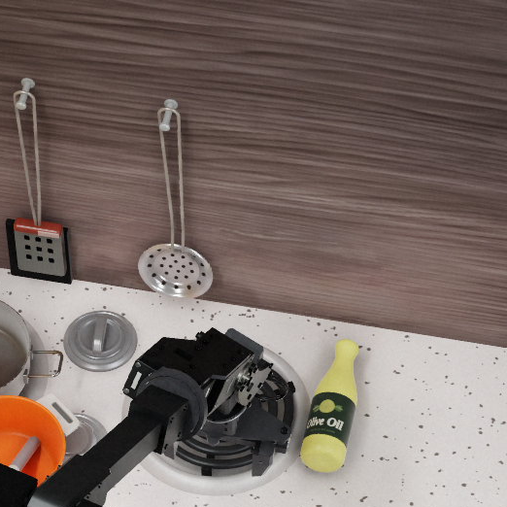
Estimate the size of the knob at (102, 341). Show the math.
True size: about 5.6 cm
Endpoints: (63, 341), (137, 341)
Size in pixels = 137 - 63 = 74 px
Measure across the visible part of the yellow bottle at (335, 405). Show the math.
True size: about 3.3 cm
Endpoints: (311, 400), (355, 410)
Size in pixels = sqrt((355 - 311)^2 + (410 - 400)^2) = 45 px
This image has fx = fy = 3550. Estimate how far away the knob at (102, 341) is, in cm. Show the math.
Depth = focal length * true size / size in pixels = 3550 * 5.6 / 74 = 268.6 cm
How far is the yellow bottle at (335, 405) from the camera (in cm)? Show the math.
Depth = focal length * true size / size in pixels = 3550 * 3.3 / 45 = 260.3 cm
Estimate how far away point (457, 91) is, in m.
2.42
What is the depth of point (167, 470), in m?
2.60
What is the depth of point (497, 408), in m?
2.62
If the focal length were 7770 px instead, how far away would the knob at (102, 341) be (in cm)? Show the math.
Depth = focal length * true size / size in pixels = 7770 * 5.6 / 74 = 588.0 cm
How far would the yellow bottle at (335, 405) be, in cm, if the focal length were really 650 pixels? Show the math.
Depth = focal length * true size / size in pixels = 650 * 3.3 / 45 = 47.7 cm
